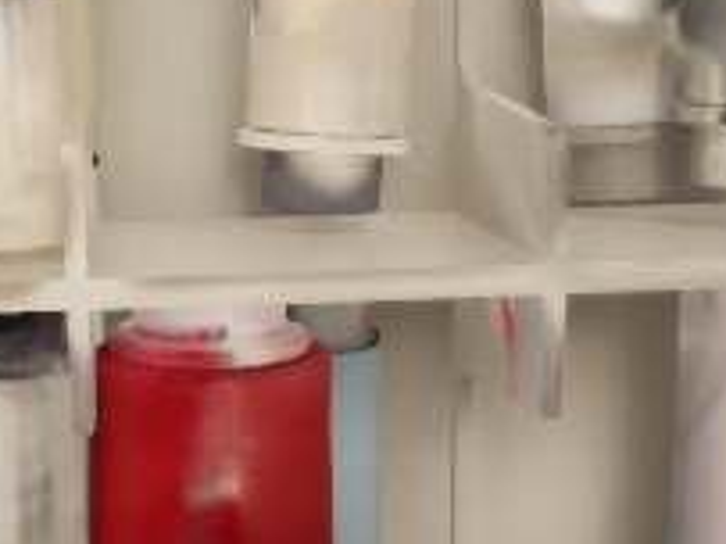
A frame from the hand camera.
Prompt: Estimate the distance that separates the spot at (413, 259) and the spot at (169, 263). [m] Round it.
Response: 0.02

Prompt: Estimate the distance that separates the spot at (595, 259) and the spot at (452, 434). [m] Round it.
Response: 0.04

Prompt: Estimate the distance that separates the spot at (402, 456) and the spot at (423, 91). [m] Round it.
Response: 0.04

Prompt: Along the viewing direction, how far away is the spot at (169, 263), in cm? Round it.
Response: 12

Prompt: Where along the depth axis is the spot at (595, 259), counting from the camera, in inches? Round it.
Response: 5

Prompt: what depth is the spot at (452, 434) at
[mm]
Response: 150

